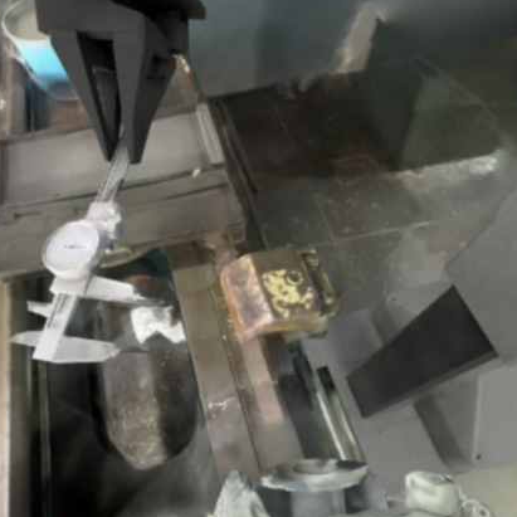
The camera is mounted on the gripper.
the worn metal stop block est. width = 4 in
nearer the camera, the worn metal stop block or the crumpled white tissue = the worn metal stop block
